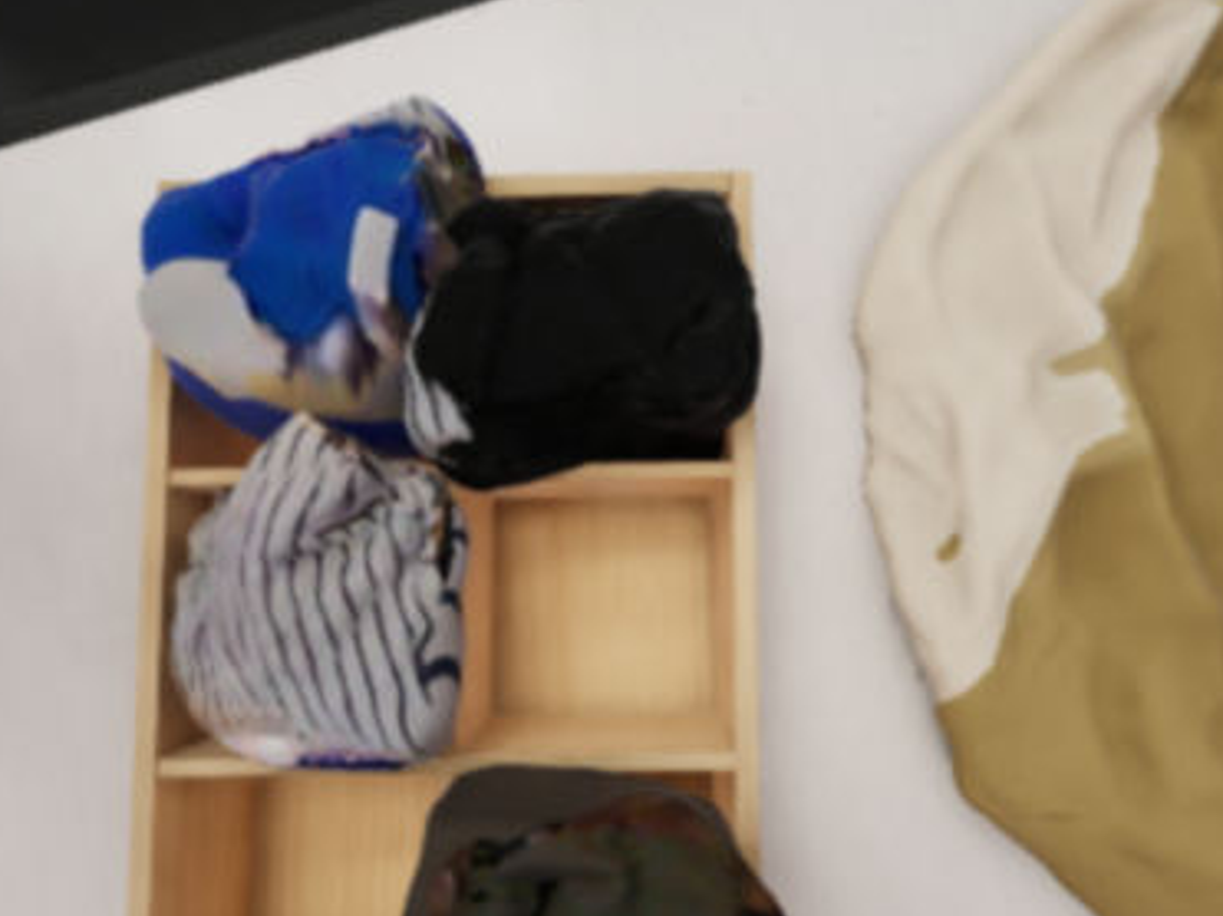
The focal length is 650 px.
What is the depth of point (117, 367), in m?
0.227
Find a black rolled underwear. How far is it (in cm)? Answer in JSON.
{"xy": [538, 291], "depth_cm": 15.5}
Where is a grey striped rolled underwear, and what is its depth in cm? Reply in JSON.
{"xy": [344, 647], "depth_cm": 15.5}
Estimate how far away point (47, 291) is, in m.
0.229
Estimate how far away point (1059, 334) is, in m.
0.199
